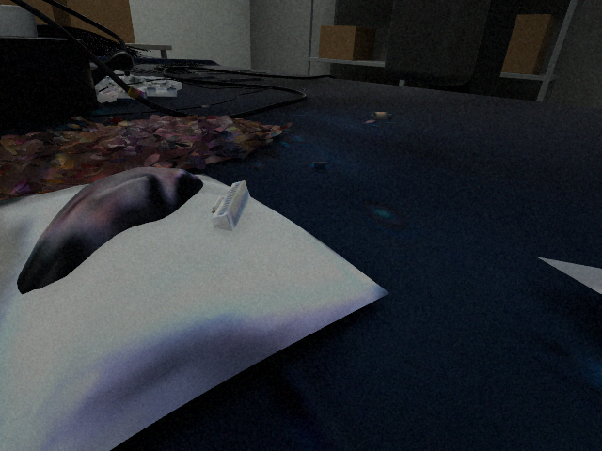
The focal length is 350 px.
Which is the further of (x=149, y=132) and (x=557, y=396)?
(x=149, y=132)

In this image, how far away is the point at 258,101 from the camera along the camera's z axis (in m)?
0.39

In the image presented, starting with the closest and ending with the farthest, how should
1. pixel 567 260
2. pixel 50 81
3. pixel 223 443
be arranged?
1. pixel 223 443
2. pixel 567 260
3. pixel 50 81

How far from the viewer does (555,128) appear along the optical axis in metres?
0.32

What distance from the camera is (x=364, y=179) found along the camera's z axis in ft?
0.56

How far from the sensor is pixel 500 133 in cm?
28.9

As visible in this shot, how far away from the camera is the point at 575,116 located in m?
0.40

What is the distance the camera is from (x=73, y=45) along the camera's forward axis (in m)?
0.26

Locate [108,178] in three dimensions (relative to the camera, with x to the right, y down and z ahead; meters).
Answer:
(-0.054, -0.013, 0.097)

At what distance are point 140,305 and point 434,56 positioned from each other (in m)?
0.71

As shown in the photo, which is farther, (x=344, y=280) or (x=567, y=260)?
(x=567, y=260)

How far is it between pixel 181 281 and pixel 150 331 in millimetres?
14

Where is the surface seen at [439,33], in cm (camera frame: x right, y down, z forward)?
(24.5, -33.9, 61.4)

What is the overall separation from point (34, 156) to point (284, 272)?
0.13 m

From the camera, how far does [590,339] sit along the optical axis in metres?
0.08

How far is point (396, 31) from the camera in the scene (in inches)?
27.26

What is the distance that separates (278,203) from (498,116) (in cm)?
32.9
